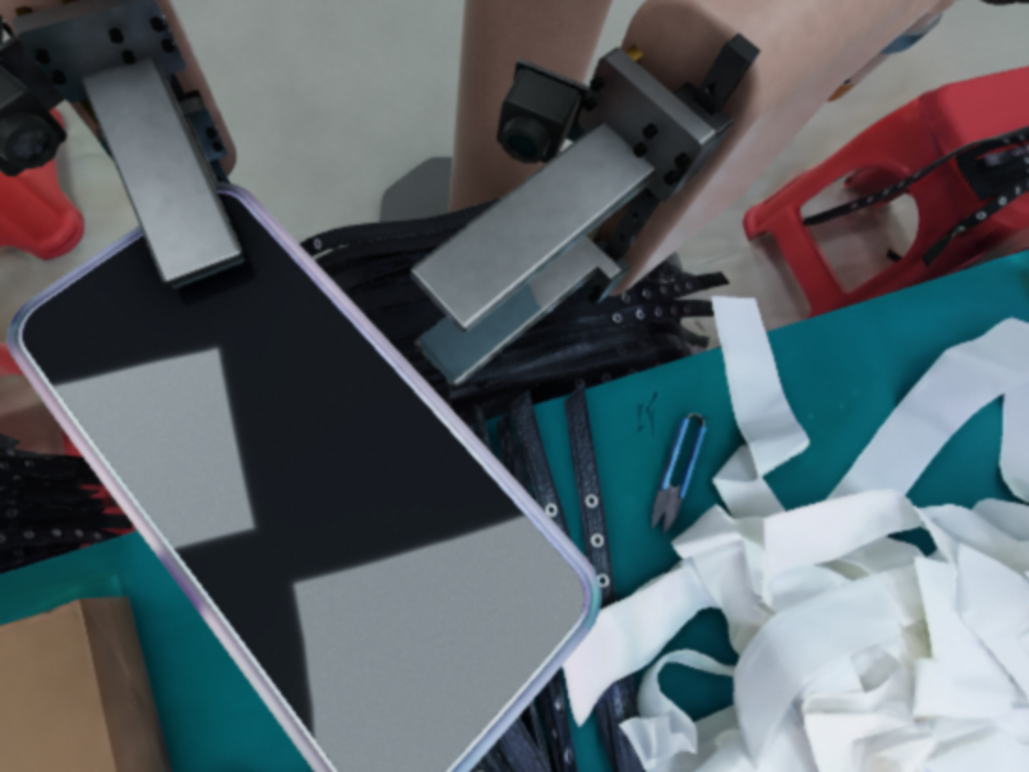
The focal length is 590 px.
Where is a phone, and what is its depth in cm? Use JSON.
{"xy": [411, 638], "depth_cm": 14.7}
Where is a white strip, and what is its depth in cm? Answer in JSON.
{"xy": [750, 355], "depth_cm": 53.9}
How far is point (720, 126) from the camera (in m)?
0.15
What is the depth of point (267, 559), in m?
0.15
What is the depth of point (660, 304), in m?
0.66
